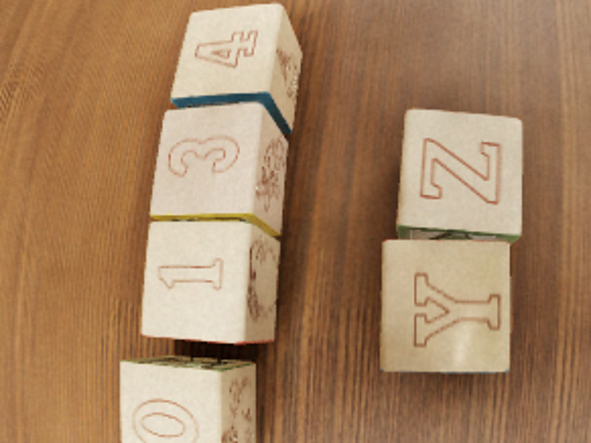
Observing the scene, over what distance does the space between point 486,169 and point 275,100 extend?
0.197ft

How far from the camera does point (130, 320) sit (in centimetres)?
15.3

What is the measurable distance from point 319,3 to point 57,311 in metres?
0.145

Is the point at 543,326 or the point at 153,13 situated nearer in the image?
the point at 543,326

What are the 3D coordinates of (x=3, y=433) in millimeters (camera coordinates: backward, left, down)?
(-158, 123, 79)

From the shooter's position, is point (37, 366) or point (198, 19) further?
point (37, 366)

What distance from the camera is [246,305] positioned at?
0.115 metres

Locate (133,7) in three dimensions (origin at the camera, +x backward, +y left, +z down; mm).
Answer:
(-185, 71, -91)

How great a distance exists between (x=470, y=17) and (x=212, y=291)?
12.3 cm

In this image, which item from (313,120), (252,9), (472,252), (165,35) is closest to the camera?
(472,252)

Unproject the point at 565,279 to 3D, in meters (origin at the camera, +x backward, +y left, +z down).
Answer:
(-0.124, -0.078, 0.016)

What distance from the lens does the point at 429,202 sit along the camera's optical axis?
0.355ft

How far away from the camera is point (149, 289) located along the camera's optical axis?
4.74 inches

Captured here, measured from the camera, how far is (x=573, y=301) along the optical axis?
0.399ft

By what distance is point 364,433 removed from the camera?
5.03 inches

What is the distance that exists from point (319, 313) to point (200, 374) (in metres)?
0.042

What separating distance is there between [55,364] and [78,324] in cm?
1.9

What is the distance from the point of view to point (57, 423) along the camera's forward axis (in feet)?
0.501

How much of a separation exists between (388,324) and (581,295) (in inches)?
2.55

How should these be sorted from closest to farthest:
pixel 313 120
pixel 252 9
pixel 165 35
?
pixel 252 9, pixel 313 120, pixel 165 35

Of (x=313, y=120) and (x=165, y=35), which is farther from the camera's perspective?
(x=165, y=35)

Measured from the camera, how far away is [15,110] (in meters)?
0.190

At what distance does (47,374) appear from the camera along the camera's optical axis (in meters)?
0.157
